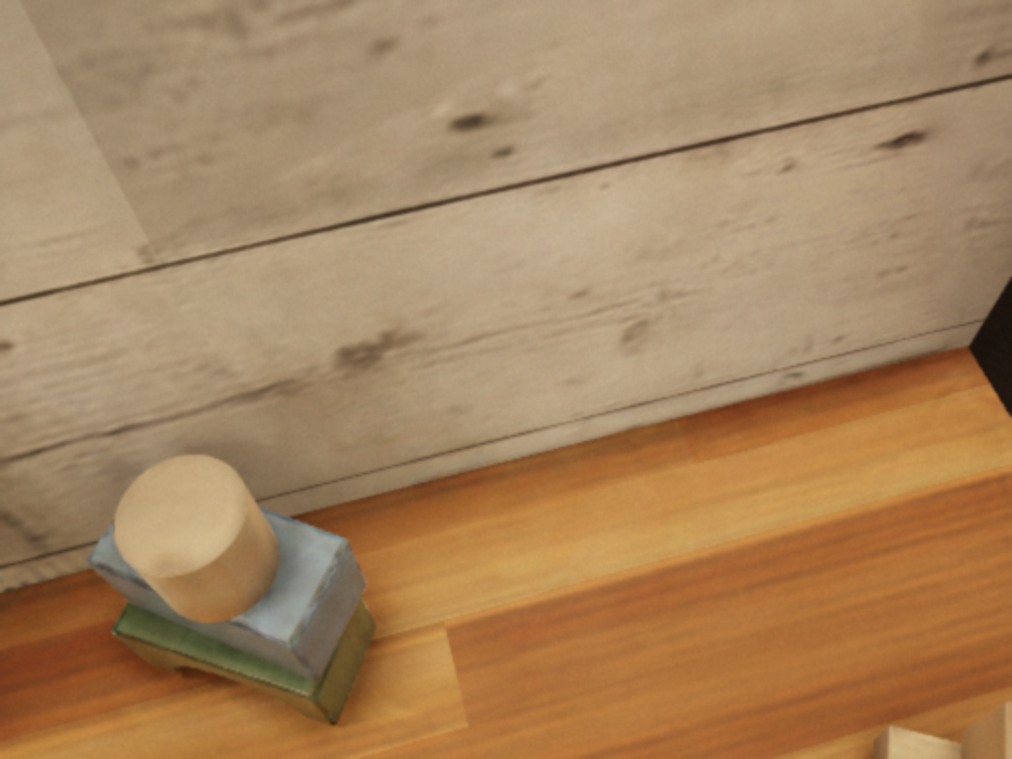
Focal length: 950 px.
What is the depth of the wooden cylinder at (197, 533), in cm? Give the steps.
Actual size: about 4.0 cm
Edges: (140, 476), (262, 598)
Apparent size = sqrt((262 - 140)^2 + (598 - 476)^2) = 173 px
Distance = focal length * actual size / apparent size = 950 * 4.0 / 173 = 22.0 cm
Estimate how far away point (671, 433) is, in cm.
31.1
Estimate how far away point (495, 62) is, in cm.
18.0
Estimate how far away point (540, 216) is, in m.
0.22
